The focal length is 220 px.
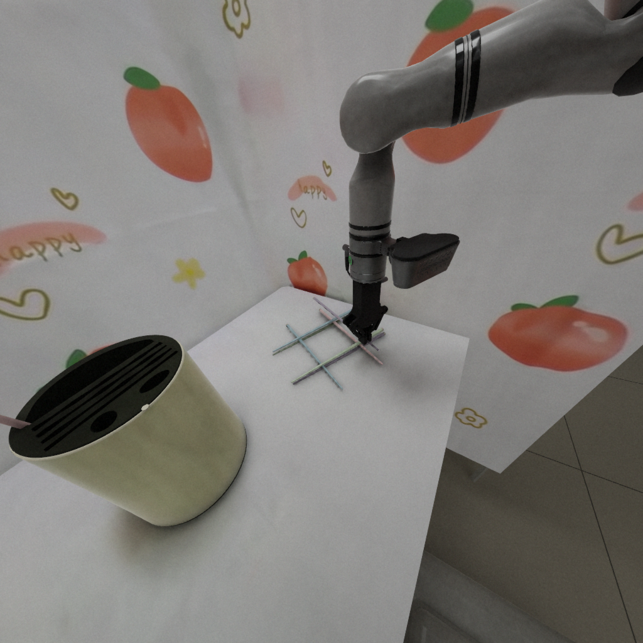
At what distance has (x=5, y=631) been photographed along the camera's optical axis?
22.9cm

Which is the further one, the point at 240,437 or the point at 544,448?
the point at 544,448

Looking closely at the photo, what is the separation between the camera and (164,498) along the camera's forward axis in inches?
9.59

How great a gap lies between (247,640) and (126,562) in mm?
170

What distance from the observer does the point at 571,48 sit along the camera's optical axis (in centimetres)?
15.9

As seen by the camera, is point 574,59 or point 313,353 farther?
point 313,353

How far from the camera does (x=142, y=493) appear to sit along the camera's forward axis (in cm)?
22.6

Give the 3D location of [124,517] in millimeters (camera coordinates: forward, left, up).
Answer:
(294, 267, -265)

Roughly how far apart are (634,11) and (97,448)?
1.675ft

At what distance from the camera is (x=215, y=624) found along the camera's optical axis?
0.218m

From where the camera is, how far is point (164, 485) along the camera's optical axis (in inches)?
9.23

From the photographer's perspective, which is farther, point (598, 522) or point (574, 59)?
point (598, 522)

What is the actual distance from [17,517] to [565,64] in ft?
2.579

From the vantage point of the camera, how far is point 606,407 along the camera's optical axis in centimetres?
103.7

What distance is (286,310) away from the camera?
64.2cm

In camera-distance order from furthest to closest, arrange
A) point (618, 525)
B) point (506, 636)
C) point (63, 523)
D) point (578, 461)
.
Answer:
point (578, 461), point (618, 525), point (506, 636), point (63, 523)

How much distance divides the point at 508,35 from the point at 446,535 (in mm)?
1175

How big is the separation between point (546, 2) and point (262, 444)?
536 mm

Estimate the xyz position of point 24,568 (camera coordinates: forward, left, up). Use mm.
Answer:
(265, 362, -300)

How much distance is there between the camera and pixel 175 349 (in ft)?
0.834

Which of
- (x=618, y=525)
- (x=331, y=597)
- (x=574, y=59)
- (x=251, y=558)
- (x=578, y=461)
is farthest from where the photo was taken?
(x=578, y=461)

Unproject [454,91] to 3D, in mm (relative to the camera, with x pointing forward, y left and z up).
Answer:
(190, -116, 200)
